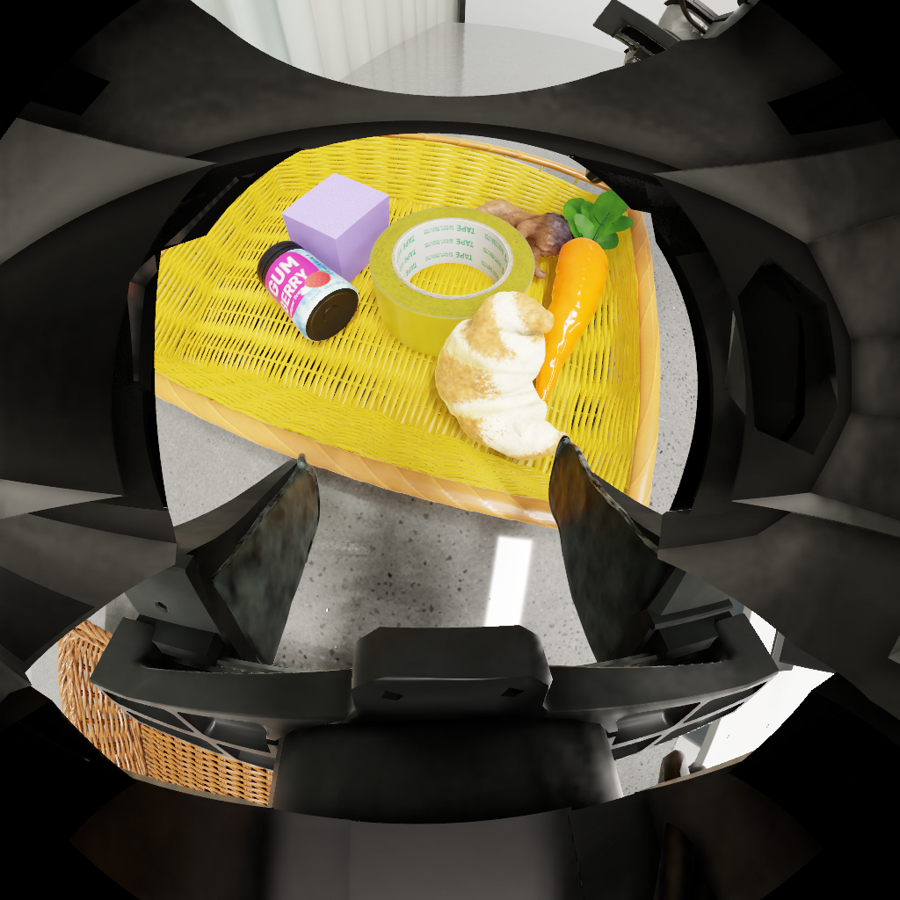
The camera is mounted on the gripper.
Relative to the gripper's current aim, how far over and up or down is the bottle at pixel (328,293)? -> It needs 64 millimetres left and 55 millimetres up.
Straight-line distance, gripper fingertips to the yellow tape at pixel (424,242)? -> Close to 201 millimetres.
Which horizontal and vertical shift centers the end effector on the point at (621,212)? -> 145 millimetres right and 122 millimetres up, roughly.
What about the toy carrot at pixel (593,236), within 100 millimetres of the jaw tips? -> Nope
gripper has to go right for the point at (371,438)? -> Nope
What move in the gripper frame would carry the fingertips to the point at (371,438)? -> It's 34 millimetres left, 21 millimetres down and 76 millimetres forward.
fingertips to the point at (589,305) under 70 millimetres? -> Nope
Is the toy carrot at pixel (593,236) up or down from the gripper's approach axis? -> The gripper should go up.
